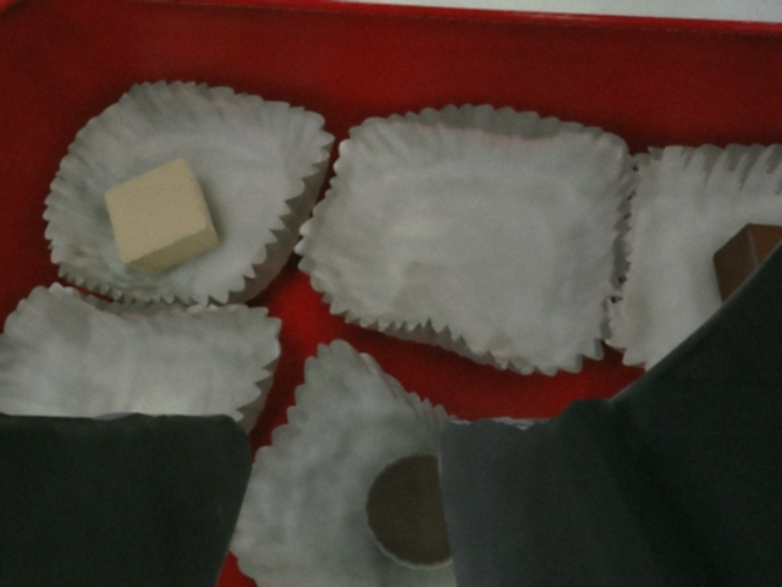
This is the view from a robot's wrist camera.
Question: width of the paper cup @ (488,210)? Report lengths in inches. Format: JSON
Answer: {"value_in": 3.2}

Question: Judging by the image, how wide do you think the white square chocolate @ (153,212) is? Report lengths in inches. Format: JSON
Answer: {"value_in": 1.1}

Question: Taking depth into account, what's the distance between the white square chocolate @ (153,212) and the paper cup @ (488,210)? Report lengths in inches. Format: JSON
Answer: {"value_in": 4.0}

